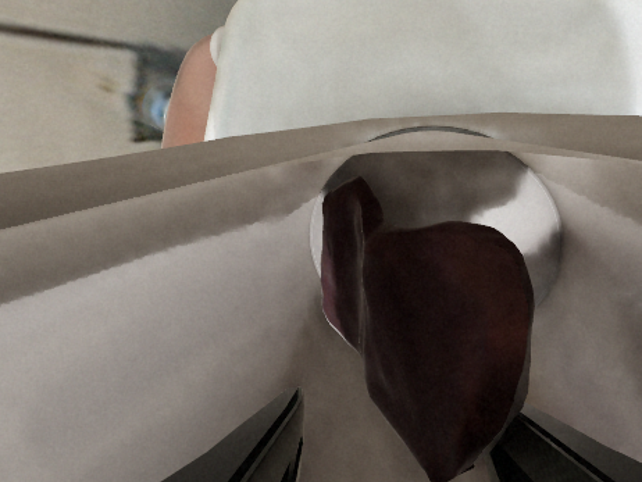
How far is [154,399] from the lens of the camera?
0.093 meters

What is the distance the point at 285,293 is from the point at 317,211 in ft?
0.152

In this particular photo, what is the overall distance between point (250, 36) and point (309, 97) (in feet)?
0.140

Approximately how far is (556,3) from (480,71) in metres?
0.036

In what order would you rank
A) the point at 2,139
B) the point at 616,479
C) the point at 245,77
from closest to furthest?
the point at 616,479
the point at 245,77
the point at 2,139

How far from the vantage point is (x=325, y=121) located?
125 millimetres

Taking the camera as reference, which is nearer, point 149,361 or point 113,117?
point 149,361

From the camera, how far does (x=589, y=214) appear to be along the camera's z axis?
2.94 inches

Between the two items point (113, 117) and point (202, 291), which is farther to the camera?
point (113, 117)

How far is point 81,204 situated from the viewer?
2.8 centimetres

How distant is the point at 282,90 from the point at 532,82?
112 mm

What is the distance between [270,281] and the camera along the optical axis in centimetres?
13.3

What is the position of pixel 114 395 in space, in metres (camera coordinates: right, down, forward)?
(-0.048, 0.036, 0.081)

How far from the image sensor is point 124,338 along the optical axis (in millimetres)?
75

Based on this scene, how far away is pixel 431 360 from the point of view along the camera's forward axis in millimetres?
61

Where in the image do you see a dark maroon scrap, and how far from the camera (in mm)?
[400, 314], 70 mm

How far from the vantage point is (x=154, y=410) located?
3.69 inches

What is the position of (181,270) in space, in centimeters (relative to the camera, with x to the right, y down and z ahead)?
(-3.3, 0.6, 7.6)
